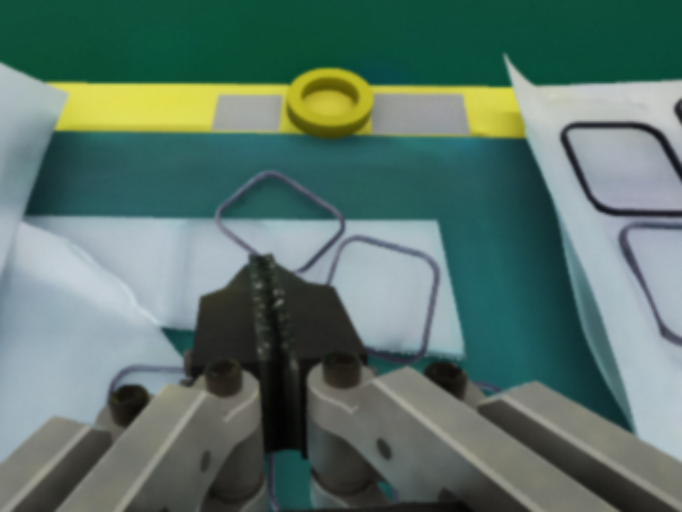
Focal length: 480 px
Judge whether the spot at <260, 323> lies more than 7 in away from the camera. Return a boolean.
false

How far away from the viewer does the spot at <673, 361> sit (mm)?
Maybe 160 mm.

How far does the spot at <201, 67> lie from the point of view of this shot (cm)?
The depth is 23.0 cm.

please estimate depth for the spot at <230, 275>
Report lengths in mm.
Close to 167 mm.

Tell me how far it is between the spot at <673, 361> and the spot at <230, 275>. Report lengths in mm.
About 132 mm apart.

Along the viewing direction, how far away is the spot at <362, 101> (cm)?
About 21.4 cm.

